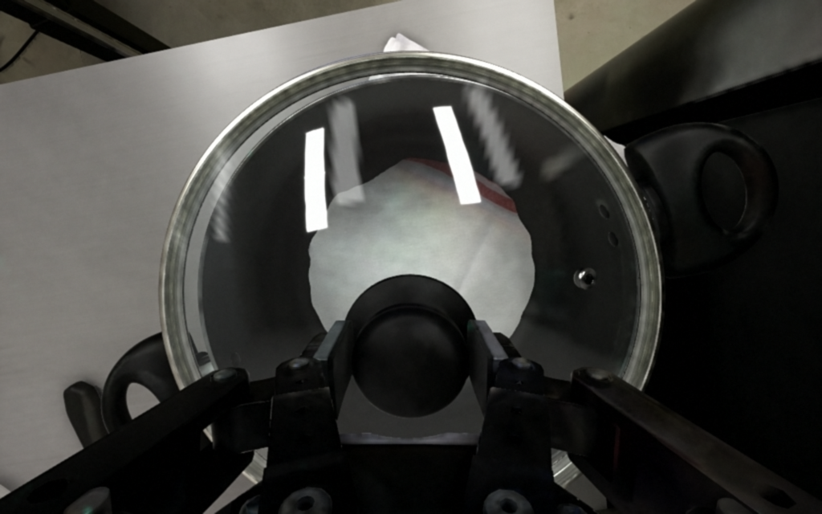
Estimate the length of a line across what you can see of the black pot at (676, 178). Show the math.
Actual size ≈ 7.7 cm
Edges: (686, 123), (733, 260)
Apparent size = √((733 − 686)² + (260 − 123)²) = 145 px
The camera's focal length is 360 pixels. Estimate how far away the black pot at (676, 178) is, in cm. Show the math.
Distance = focal length × actual size ÷ apparent size = 360 × 7.7 ÷ 145 = 19.1 cm
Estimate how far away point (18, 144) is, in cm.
29.8
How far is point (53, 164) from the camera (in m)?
0.301
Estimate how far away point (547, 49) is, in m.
0.280
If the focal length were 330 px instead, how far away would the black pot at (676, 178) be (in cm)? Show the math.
Distance = focal length × actual size ÷ apparent size = 330 × 7.7 ÷ 145 = 17.5 cm
